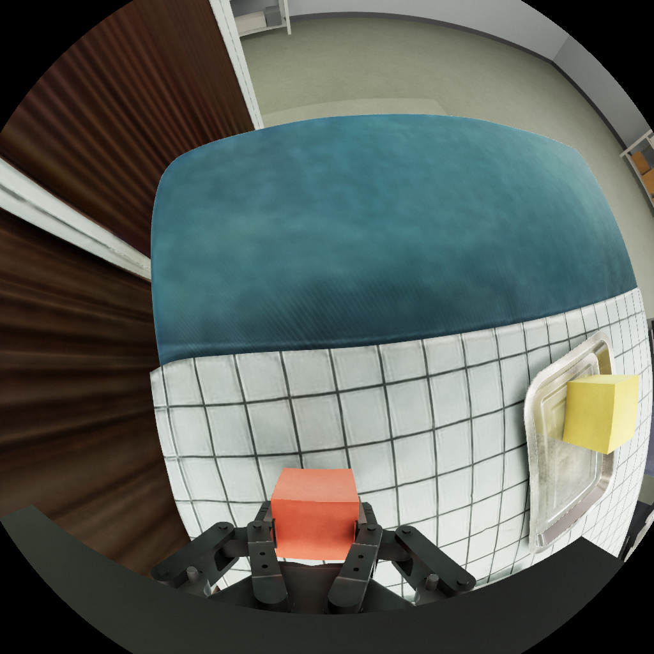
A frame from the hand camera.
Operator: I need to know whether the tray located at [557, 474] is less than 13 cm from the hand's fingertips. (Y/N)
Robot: N
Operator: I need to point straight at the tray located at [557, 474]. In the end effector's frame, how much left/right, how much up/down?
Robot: right: 27.6 cm, down: 4.2 cm
